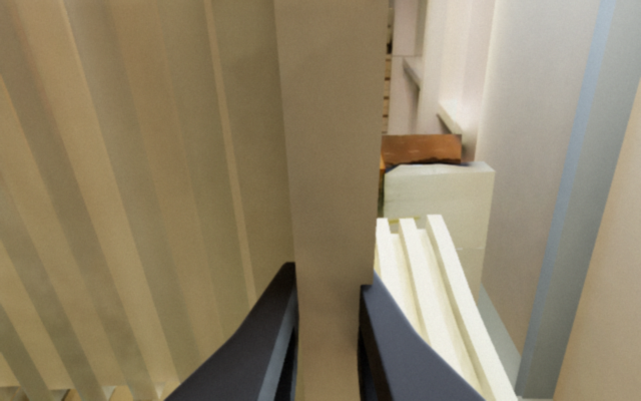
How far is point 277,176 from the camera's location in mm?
119

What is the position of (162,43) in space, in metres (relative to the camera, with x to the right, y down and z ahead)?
(-0.055, -0.055, 0.158)

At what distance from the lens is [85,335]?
0.803 feet

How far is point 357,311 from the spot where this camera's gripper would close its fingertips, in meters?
0.015

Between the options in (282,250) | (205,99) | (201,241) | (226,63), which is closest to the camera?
(226,63)

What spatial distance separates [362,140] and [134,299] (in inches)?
7.63

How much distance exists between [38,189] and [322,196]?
167 mm

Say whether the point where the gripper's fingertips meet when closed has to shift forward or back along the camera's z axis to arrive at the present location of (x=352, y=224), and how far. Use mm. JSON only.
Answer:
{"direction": "back", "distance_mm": 27}

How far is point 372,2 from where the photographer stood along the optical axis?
61 mm

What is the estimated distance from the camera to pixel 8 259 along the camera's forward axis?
217 mm

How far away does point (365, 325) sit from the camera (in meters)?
0.087

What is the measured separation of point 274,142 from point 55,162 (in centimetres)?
12.3

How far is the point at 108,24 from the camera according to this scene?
15.5 centimetres

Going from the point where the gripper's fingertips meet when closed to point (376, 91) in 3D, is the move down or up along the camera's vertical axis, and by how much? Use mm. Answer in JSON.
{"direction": "up", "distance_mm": 37}

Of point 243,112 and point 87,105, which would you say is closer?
point 243,112

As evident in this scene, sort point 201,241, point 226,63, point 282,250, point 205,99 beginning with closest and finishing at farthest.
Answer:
point 226,63
point 282,250
point 205,99
point 201,241

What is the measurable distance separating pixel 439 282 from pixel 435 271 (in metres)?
0.018

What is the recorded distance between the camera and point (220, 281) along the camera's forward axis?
21.8cm

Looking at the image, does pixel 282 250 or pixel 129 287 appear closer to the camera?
pixel 282 250

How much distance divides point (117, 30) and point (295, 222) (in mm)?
116

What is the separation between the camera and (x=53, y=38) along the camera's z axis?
0.522 ft

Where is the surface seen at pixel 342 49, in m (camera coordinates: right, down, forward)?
(0.003, -0.022, 0.065)

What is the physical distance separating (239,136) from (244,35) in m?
0.025

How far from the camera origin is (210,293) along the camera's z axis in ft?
0.731

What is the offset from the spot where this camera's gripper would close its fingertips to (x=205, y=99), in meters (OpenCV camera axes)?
(-0.045, -0.058, 0.056)

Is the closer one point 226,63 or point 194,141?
point 226,63

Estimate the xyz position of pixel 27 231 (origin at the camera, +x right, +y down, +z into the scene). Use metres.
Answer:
(-0.136, 0.014, 0.208)
